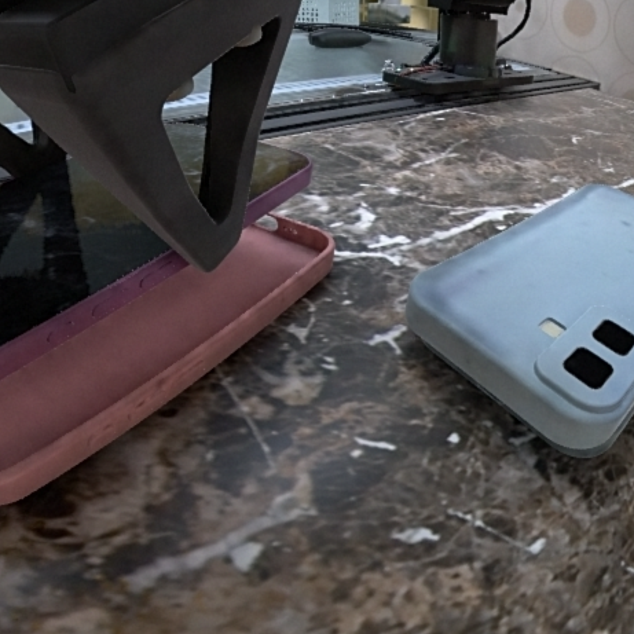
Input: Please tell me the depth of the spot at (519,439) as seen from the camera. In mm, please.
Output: 125
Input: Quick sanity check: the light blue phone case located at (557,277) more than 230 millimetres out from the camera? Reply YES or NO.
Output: NO
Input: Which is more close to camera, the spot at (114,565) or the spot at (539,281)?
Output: spot at (114,565)
